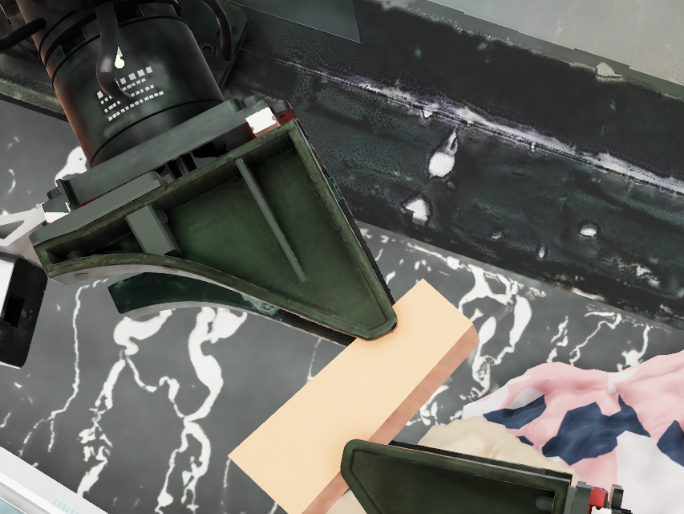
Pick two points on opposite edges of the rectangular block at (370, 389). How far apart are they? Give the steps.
True span ≈ 9.2 cm
Edge pixels: (267, 493), (454, 306)
Span in pixels = sqrt((454 - 267)^2 + (493 - 306)^2) = 264 px
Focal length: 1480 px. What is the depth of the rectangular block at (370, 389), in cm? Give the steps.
Depth = focal length * true span / span in pixels = 1480 * 9.2 / 264 = 51.6 cm
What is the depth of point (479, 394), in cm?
78.5
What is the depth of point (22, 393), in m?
0.785
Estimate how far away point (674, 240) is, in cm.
81.7
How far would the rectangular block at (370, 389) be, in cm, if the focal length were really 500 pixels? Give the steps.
Depth = focal length * true span / span in pixels = 500 * 9.2 / 264 = 17.4 cm
